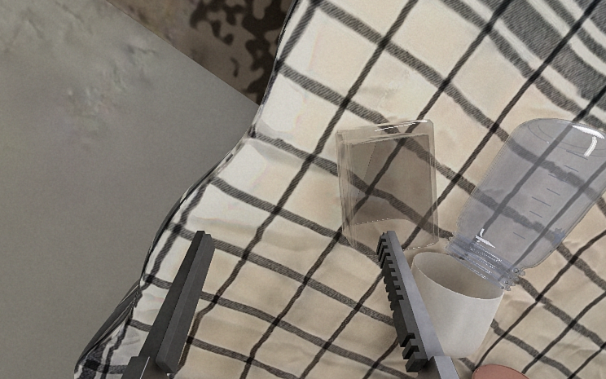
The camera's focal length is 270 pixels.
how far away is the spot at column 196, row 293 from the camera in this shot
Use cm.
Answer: 11.1 centimeters from the camera.
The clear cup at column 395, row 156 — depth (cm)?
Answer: Depth: 17.0 centimeters.
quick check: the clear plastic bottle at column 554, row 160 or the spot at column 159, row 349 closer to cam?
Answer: The spot at column 159, row 349, I think.
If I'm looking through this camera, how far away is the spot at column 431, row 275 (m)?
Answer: The spot at column 431, row 275 sits about 0.262 meters away.
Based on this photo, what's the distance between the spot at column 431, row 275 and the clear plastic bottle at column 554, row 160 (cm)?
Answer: Just about 13.8 centimeters.
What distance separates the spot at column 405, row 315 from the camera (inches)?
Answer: That's 3.8 inches.
